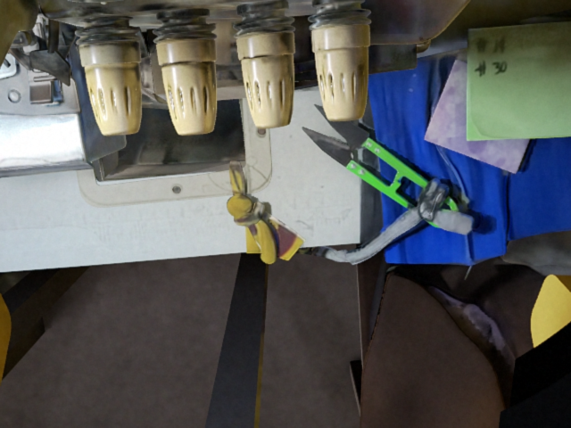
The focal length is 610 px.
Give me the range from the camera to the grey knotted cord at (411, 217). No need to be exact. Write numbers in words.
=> Sixteen inches
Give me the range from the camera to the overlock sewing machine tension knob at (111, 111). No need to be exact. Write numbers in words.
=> Nine inches
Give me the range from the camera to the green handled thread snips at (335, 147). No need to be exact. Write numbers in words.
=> Sixteen inches
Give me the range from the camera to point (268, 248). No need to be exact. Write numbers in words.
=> Seventeen inches
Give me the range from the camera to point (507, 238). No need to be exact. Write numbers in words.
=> Seventeen inches
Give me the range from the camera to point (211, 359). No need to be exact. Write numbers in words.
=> Fifty inches
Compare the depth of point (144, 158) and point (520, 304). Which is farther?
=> Point (520, 304)
